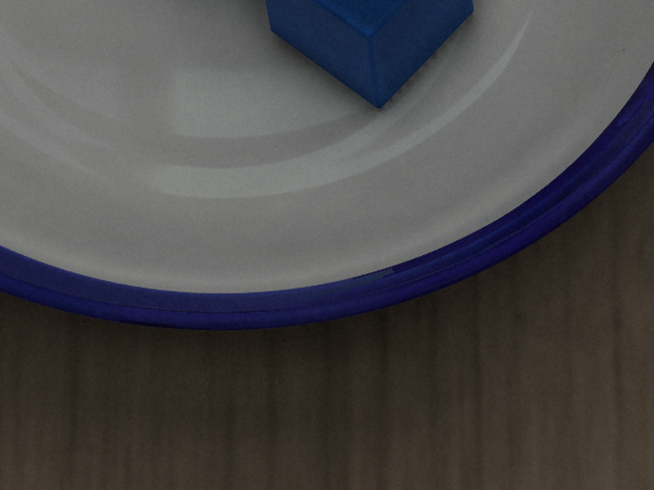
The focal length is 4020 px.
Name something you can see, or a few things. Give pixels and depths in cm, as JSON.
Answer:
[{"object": "blue block", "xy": [352, 18], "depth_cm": 51.3}]

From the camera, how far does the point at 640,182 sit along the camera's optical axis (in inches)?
21.12

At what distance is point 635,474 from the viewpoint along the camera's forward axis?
520mm

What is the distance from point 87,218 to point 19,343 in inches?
0.80

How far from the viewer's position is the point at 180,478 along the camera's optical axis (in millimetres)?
519

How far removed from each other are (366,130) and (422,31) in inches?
0.60

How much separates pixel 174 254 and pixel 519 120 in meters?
0.049

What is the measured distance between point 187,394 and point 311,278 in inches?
1.30

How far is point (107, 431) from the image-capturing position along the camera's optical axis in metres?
0.522

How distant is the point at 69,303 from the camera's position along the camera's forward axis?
48.9cm

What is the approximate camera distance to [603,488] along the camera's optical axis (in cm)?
51.9

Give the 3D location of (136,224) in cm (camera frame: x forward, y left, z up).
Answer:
(51.9, 2.5, 0.3)

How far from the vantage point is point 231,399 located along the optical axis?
1.718 ft

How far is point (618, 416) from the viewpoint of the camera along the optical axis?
52.3cm

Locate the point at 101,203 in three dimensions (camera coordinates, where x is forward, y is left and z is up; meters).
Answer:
(0.521, 0.029, 0.005)
